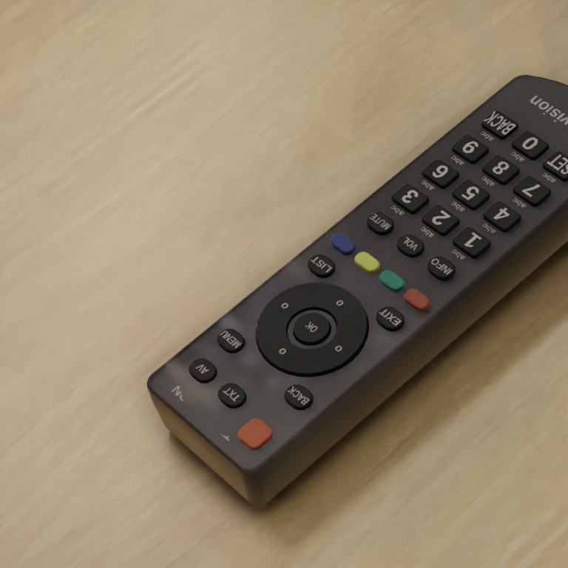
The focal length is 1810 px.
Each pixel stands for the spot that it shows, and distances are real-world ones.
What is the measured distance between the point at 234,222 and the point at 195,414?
90mm

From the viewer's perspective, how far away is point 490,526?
0.487 meters

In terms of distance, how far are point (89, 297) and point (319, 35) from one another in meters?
0.125

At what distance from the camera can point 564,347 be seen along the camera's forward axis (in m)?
0.519

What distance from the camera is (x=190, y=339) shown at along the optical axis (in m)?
0.536

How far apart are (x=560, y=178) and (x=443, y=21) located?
103 millimetres

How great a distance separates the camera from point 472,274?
506 millimetres

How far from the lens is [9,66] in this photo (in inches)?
24.21

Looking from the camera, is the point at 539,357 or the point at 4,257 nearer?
the point at 539,357

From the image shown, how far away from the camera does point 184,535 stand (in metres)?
0.497

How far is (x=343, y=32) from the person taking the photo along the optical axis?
0.606 metres

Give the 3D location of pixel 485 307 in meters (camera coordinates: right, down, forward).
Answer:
(0.058, 0.007, 0.518)

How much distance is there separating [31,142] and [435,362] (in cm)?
16.0

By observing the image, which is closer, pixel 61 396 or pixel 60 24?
pixel 61 396

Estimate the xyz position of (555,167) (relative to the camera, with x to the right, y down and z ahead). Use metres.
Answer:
(0.078, -0.034, 0.524)

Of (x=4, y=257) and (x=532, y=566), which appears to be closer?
(x=532, y=566)

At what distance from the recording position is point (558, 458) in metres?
0.497
